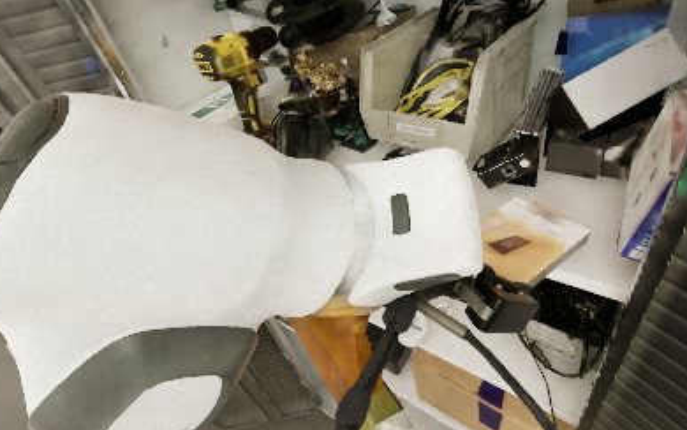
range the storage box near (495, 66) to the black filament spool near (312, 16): 14 inches
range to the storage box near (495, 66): 20 inches
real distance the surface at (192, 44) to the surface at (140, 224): 33 inches
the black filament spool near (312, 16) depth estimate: 26 inches
